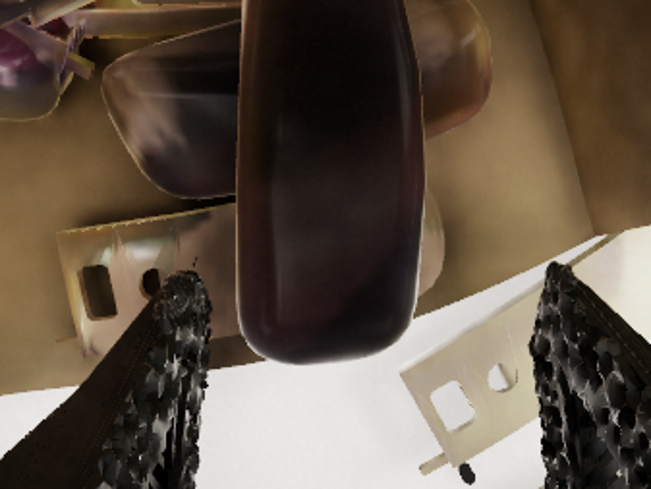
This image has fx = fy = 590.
(1) Can you tell how far the surface at (x=364, y=259) is from the camera in inches? Spell it out.
Solution: five inches
(2) closest to cam between the surface at (x=518, y=178) and the surface at (x=437, y=0)?
Solution: the surface at (x=437, y=0)
(3) Give the depth of the surface at (x=574, y=101) relative to the camera. Report lengths in inches. Spell it out.
Solution: six inches
